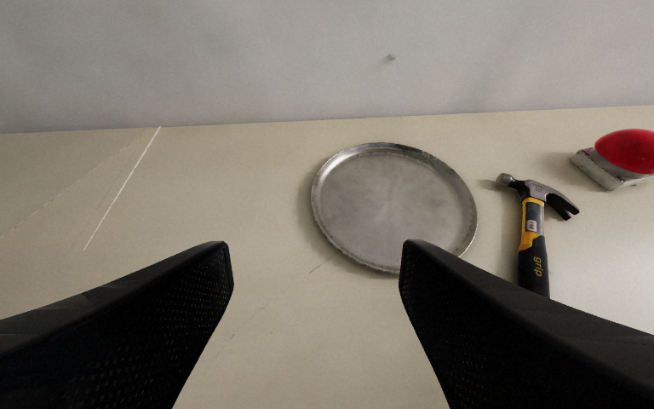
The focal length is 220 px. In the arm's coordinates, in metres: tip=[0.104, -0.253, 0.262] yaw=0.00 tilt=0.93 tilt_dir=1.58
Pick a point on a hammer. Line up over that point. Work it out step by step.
Hammer: at (533, 245)
Where the gripper would land: (325, 332)
Offset right in the picture ≈ 0.280 m
Offset up in the picture ≈ 0.099 m
Picture right, in the arm's axes = (cos(yaw), sin(yaw)) = (cos(0.00), sin(0.00)) = (1.000, 0.000)
Picture up, in the arm's axes = (-sin(yaw), cos(yaw)) = (0.000, 1.000)
Move = offset right × picture right + offset up × picture up = 0.280 × (1.000, 0.000) + 0.099 × (0.000, 1.000) = (0.280, 0.099) m
New position = tip + move = (0.104, -0.253) + (0.280, 0.099) = (0.384, -0.154) m
Distance to move = √(0.280² + 0.099²) = 0.297 m
Lined up before the move (within 0.02 m)? 0.297 ≥ 0.02, so no
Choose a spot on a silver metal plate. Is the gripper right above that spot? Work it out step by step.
Silver metal plate: at (385, 211)
Where the gripper would land: (325, 332)
Offset right in the picture ≈ 0.096 m
Offset up in the picture ≈ 0.169 m
Picture right, in the arm's axes = (cos(yaw), sin(yaw)) = (cos(0.00), sin(0.00)) = (1.000, 0.000)
Picture up, in the arm's axes = (-sin(yaw), cos(yaw)) = (0.000, 1.000)
Move = offset right × picture right + offset up × picture up = 0.096 × (1.000, 0.000) + 0.169 × (0.000, 1.000) = (0.096, 0.169) m
New position = tip + move = (0.104, -0.253) + (0.096, 0.169) = (0.200, -0.084) m
Distance to move = √(0.096² + 0.169²) = 0.194 m
Lined up (within 0.02 m)? 0.194 ≥ 0.02, so no
